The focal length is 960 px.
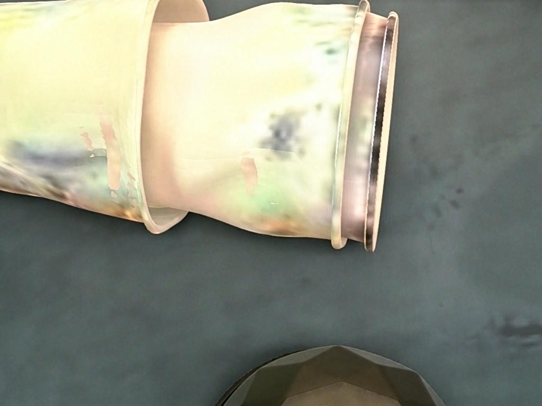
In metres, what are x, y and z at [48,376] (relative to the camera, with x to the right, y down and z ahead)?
(-0.072, 0.056, 0.308)

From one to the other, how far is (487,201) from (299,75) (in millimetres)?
98

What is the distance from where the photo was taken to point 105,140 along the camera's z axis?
0.28 m

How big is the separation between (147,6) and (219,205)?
61mm

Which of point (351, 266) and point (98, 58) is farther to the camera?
point (351, 266)

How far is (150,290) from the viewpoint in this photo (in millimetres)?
317

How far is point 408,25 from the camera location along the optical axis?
0.35 metres

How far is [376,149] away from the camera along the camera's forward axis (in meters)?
0.26

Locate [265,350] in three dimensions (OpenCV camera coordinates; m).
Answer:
(-0.002, 0.048, 0.311)

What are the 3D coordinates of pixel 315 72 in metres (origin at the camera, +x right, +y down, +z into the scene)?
(0.012, -0.036, 0.264)

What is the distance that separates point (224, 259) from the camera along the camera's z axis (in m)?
0.32

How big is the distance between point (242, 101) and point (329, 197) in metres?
0.04

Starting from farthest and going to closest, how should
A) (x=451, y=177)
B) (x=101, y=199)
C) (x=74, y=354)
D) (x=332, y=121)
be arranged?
1. (x=451, y=177)
2. (x=74, y=354)
3. (x=101, y=199)
4. (x=332, y=121)

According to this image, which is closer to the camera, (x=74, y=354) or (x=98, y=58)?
(x=98, y=58)

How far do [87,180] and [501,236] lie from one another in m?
0.14

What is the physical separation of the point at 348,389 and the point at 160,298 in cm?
9.9

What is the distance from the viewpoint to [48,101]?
267 millimetres

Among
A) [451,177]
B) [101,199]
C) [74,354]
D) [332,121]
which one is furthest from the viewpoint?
[451,177]

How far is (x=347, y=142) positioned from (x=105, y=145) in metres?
0.07

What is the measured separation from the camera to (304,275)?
0.32 metres

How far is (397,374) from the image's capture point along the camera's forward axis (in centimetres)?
24.7

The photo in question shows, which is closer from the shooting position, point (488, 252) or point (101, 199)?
point (101, 199)

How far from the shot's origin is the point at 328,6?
292 mm
